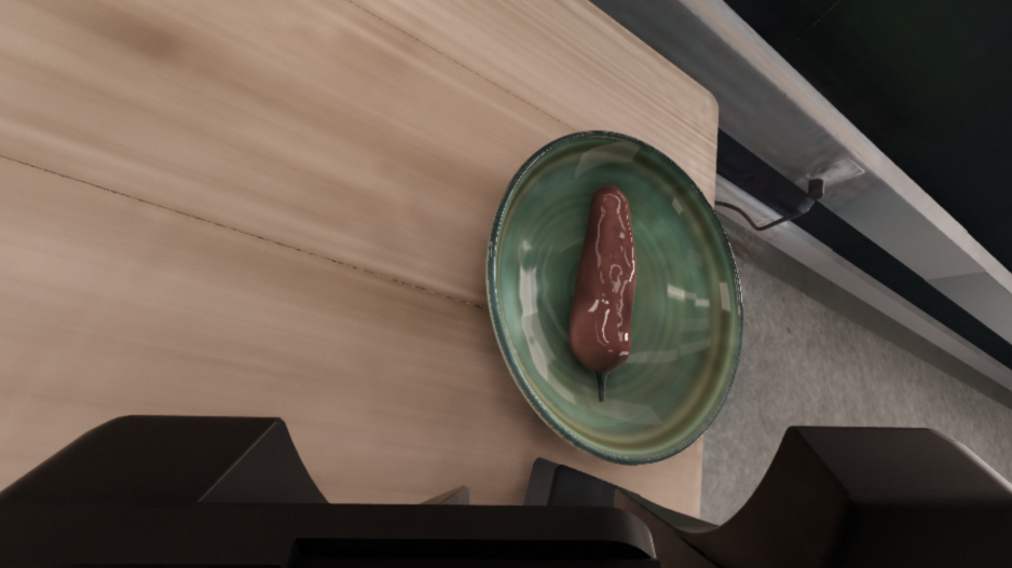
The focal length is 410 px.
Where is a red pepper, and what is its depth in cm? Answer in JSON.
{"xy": [603, 296], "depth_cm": 25.2}
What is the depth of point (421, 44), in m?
0.275
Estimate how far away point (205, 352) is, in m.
0.180
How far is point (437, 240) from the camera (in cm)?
24.7
